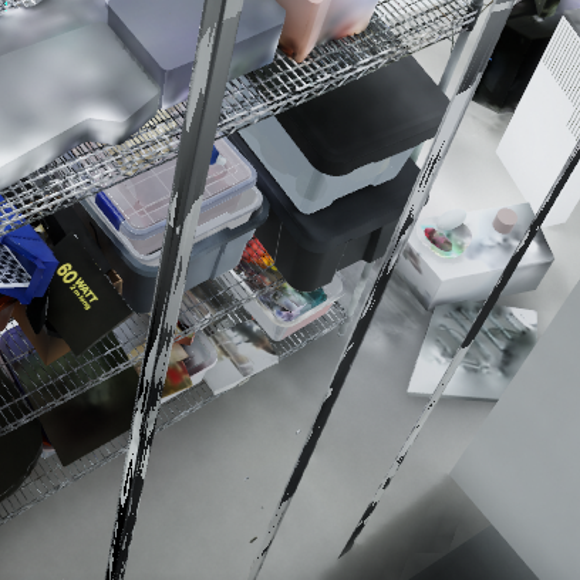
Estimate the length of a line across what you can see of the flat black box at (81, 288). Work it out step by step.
Real span ≈ 16.7 cm
Endpoints: (45, 316), (103, 272)
Span in pixels = √((103 - 45)² + (316 - 272)²) = 73 px
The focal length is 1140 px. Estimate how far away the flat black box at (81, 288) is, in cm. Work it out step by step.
Distance = focal length · real span / span in pixels = 1140 · 16.7 / 73 = 260.8 cm
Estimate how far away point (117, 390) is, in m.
3.178
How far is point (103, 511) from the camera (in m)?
3.328
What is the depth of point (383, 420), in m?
3.715
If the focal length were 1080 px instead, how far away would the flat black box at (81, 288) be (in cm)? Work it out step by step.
Distance = focal length · real span / span in pixels = 1080 · 16.7 / 73 = 247.1 cm
